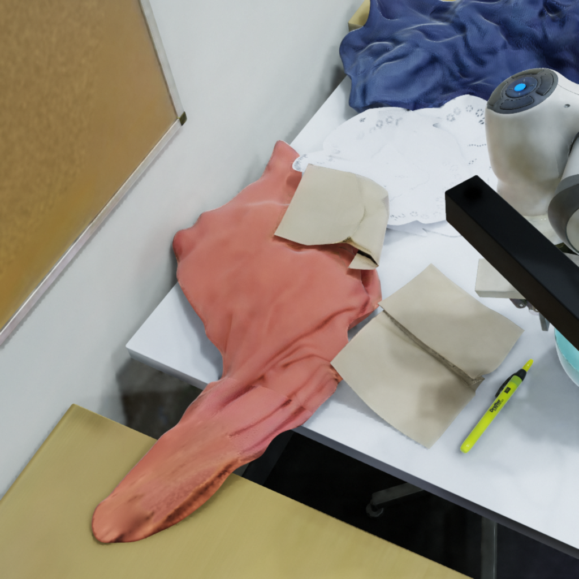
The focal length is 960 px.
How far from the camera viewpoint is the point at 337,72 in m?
1.747

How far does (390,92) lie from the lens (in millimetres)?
1517

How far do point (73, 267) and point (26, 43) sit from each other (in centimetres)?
30.5

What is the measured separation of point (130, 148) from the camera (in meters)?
1.254

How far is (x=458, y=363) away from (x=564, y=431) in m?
0.151

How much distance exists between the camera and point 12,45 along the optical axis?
102.0cm

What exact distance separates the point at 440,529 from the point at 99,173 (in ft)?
3.385

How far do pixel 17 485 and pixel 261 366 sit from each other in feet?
1.140

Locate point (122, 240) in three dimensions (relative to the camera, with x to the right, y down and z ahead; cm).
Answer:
(-22.6, -6.6, 130.8)

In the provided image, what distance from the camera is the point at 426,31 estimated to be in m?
1.580

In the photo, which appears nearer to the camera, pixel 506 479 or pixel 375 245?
pixel 506 479

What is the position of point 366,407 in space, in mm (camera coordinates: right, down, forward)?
(97, 148, 1205)

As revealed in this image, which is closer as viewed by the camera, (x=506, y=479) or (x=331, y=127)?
(x=506, y=479)

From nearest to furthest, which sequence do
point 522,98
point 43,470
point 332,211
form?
point 522,98 < point 43,470 < point 332,211

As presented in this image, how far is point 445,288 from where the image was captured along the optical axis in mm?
1291

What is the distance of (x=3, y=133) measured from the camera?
1045 mm

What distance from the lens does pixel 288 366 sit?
1179 mm
